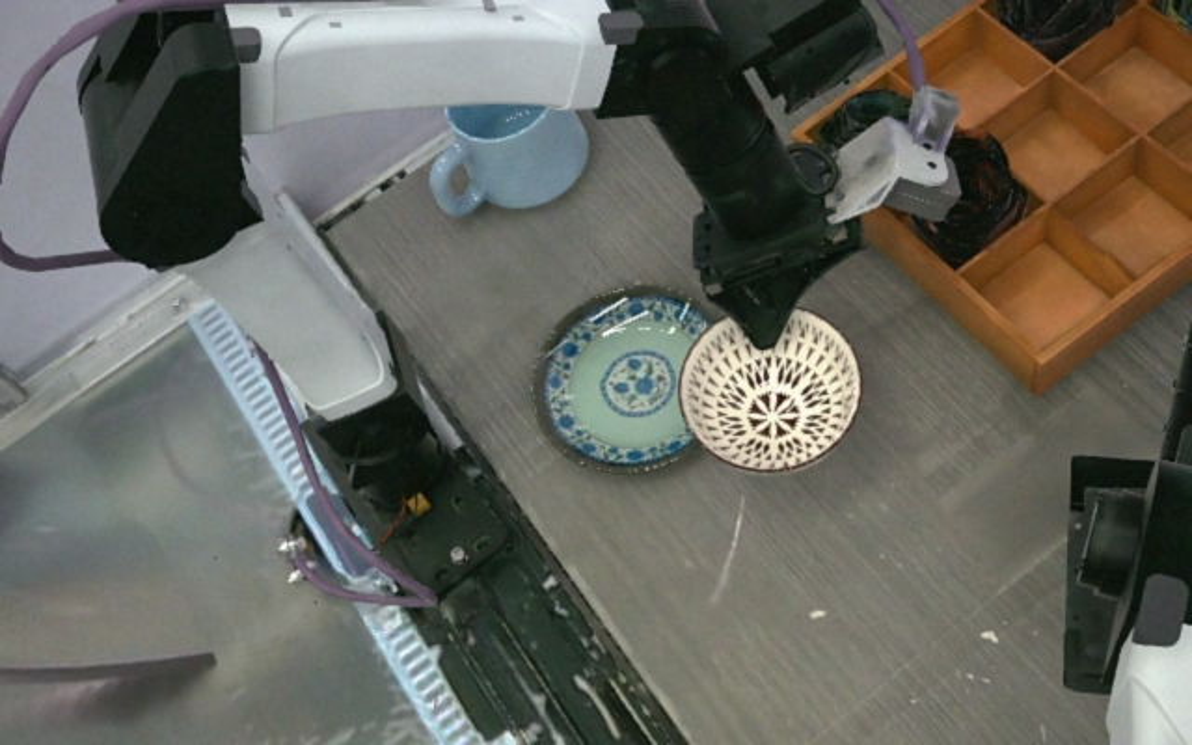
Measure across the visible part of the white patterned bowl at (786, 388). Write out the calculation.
Real span ≈ 11.5 cm
Edges: (680, 405), (863, 381)
Span in pixels = √((863 - 680)² + (405 - 381)²) = 185 px
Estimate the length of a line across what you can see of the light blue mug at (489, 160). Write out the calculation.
Real span ≈ 12.7 cm
Edges: (435, 160), (586, 160)
Span in pixels = 586 - 435 = 151 px
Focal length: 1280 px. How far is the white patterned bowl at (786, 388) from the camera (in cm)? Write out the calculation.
Depth = focal length · real span / span in pixels = 1280 · 11.5 / 185 = 79.6 cm
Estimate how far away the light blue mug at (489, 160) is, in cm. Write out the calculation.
Depth = focal length · real span / span in pixels = 1280 · 12.7 / 151 = 107.7 cm
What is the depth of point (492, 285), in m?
1.024
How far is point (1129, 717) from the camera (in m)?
0.360
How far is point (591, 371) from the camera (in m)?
0.961
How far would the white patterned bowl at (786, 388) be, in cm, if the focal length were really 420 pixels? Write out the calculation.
Depth = focal length · real span / span in pixels = 420 · 11.5 / 185 = 26.1 cm
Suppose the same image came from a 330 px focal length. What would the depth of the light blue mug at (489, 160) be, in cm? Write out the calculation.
Depth = focal length · real span / span in pixels = 330 · 12.7 / 151 = 27.8 cm
